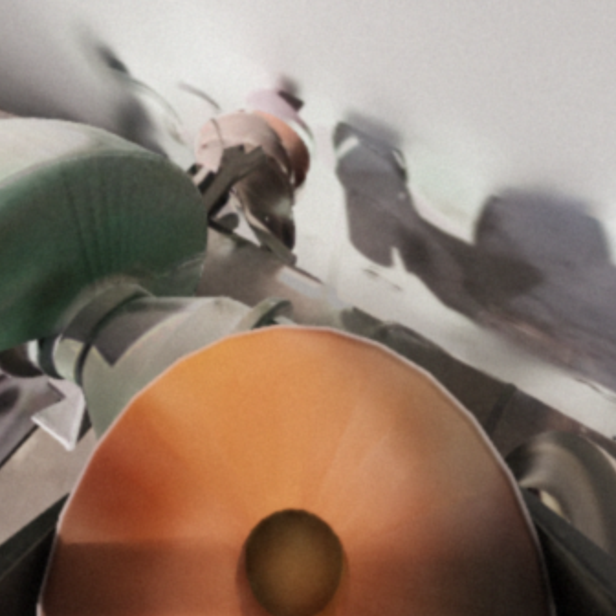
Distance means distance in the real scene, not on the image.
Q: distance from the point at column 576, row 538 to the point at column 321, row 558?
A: Somewhere around 47 mm.
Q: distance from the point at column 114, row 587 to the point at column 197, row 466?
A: Somewhere around 22 mm.
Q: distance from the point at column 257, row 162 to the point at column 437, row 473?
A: Somewhere around 425 mm.
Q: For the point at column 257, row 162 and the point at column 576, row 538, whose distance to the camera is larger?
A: Probably the point at column 257, row 162.
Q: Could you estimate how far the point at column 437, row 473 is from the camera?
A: Estimated at 80 mm.
